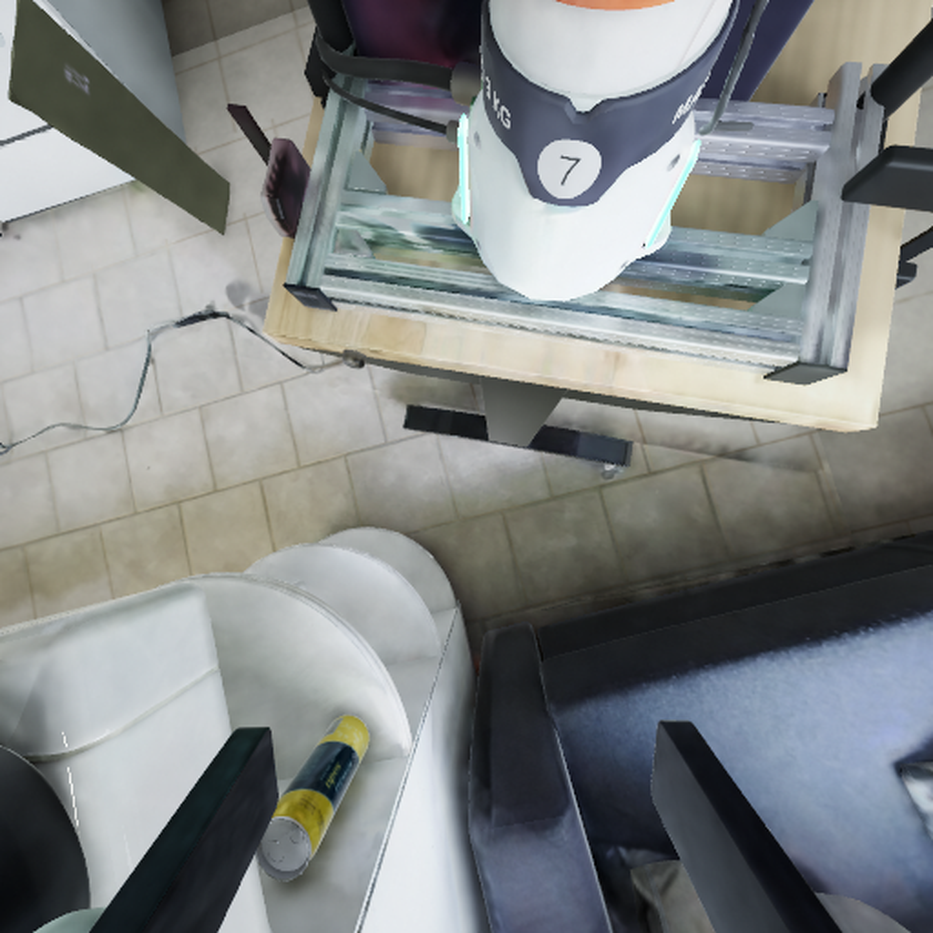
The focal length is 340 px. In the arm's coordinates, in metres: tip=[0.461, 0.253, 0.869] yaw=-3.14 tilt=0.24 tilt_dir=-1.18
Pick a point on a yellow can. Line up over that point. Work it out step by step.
Yellow can: pixel (314, 784)
Where the gripper would land: (494, 504)
Offset right in the picture ≈ -0.178 m
Offset up in the picture ≈ -0.244 m
Picture right, in the arm's axes = (cos(yaw), sin(yaw)) = (cos(-3.14), sin(-3.14)) = (-1.000, -0.002)
Picture up, in the arm's axes = (-sin(yaw), cos(yaw)) = (0.002, -1.000)
Move = offset right · picture right + offset up · picture up = -0.178 · (-1.000, -0.002) + (-0.244) · (0.002, -1.000) = (0.178, 0.244) m
Goal = tip + move = (0.461, 0.253) + (0.178, 0.244) = (0.639, 0.497) m
Distance to move = √(0.178² + 0.244²) = 0.302 m
Lined up before the move (within 0.02 m)? 0.302 ≥ 0.02, so no
